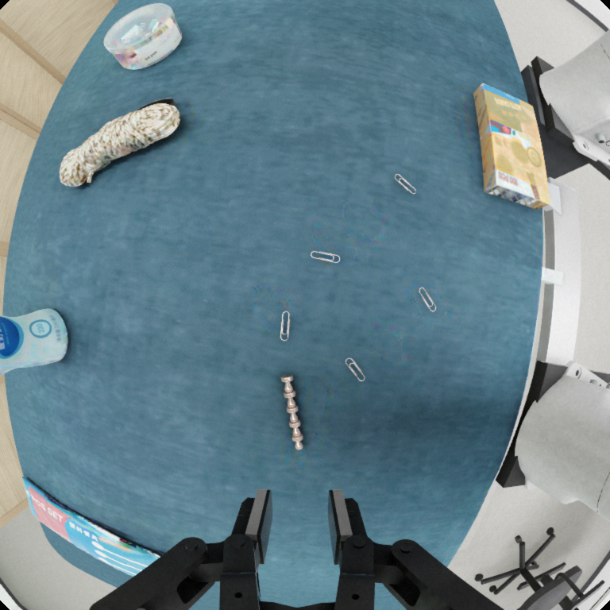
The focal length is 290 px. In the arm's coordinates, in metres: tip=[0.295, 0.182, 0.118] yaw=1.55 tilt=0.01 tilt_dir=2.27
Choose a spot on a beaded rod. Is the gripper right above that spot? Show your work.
Beaded rod: pixel (295, 437)
Where the gripper would land: (301, 407)
Offset right in the image ≈ -0.006 m
Offset up in the image ≈ -0.028 m
Image right, in the arm's axes = (cos(yaw), sin(yaw)) = (cos(1.55), sin(1.55)) = (0.021, 1.000)
Image up, in the arm's axes = (-sin(yaw), cos(yaw)) = (-1.000, 0.021)
Move = offset right × image right + offset up × image up = -0.006 × (0.021, 1.000) + (-0.028) × (-1.000, 0.021) = (0.028, -0.007) m
Target = tip + move = (0.295, 0.182) + (0.028, -0.007) = (0.323, 0.175) m
Distance to move = √(0.028² + (-0.007)²) = 0.029 m
Lined up (within 0.02 m)? 0.029 ≥ 0.02, so no
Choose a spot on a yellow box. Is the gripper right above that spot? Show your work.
Yellow box: pixel (503, 133)
Where the gripper would land: (301, 407)
Offset right in the image ≈ 0.234 m
Offset up in the image ≈ 0.303 m
Image right, in the arm's axes = (cos(yaw), sin(yaw)) = (cos(1.55), sin(1.55)) = (0.021, 1.000)
Image up, in the arm's axes = (-sin(yaw), cos(yaw)) = (-1.000, 0.021)
Move = offset right × image right + offset up × image up = 0.234 × (0.021, 1.000) + 0.303 × (-1.000, 0.021) = (-0.298, 0.240) m
Target = tip + move = (0.295, 0.182) + (-0.298, 0.240) = (-0.003, 0.422) m
Distance to move = √((-0.298)² + 0.240²) = 0.383 m
Lined up (within 0.02 m)? 0.383 ≥ 0.02, so no
